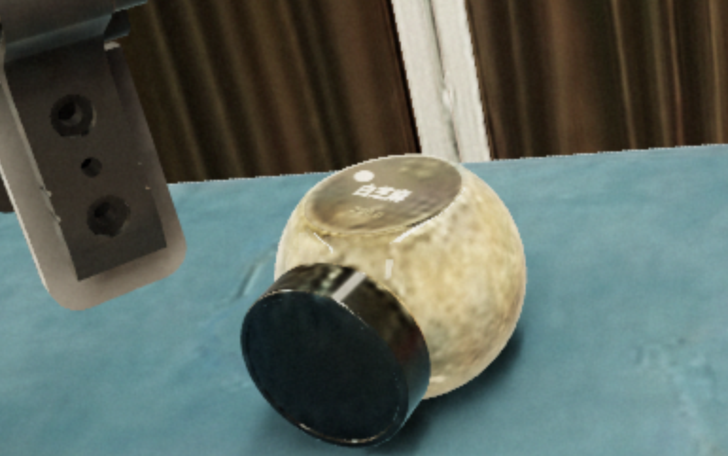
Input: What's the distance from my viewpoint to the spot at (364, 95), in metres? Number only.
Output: 0.946
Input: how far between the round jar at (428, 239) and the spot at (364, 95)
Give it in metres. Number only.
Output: 0.549
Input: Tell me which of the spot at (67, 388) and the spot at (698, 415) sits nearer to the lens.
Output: spot at (698, 415)
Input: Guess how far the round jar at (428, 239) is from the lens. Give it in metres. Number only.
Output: 0.408
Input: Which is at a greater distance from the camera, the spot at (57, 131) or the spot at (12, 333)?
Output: spot at (12, 333)
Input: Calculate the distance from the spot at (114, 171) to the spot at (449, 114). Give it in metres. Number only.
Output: 0.758
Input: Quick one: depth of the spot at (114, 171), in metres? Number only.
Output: 0.182
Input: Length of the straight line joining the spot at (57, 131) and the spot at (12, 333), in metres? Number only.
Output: 0.394
